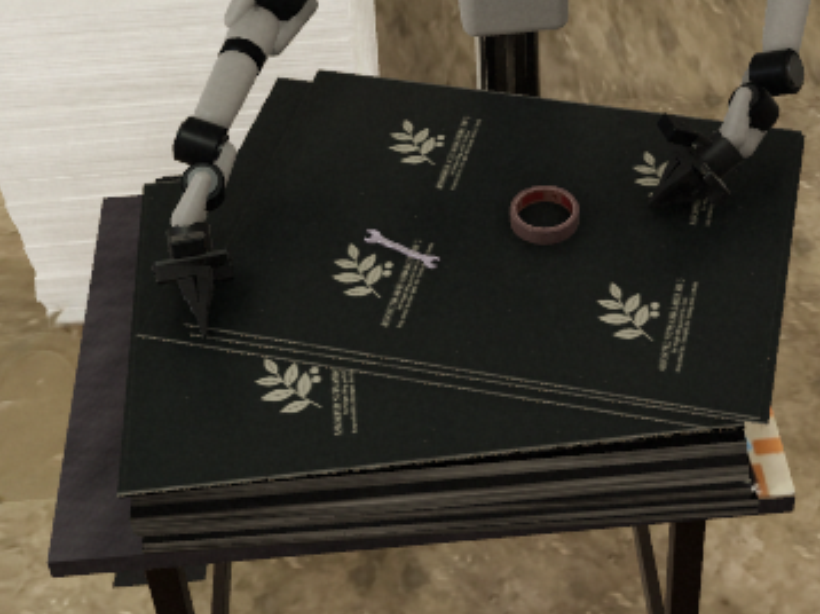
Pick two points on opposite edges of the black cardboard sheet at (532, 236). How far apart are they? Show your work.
Physical span ≈ 75.0 cm
Edge pixels: (252, 194), (781, 275)
Span in pixels = sqrt((781 - 252)^2 + (275 - 194)^2) = 535 px
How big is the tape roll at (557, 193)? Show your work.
Physical span ≈ 9.4 cm
Edge pixels: (511, 215), (579, 215)
Span in pixels = 579 - 511 = 68 px
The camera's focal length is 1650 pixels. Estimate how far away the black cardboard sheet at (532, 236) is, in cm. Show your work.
Distance from the camera = focal length * physical span / span in pixels = 1650 * 75.0 / 535 = 231.3 cm
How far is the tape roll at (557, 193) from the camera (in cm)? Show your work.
Distance from the camera = focal length * physical span / span in pixels = 1650 * 9.4 / 68 = 228.1 cm
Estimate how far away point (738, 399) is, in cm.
203.3
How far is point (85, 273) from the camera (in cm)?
329.8
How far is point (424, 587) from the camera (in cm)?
287.1
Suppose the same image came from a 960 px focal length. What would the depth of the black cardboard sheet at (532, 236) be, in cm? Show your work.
Distance from the camera = focal length * physical span / span in pixels = 960 * 75.0 / 535 = 134.6 cm
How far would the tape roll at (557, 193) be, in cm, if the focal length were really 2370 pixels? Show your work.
Distance from the camera = focal length * physical span / span in pixels = 2370 * 9.4 / 68 = 327.6 cm
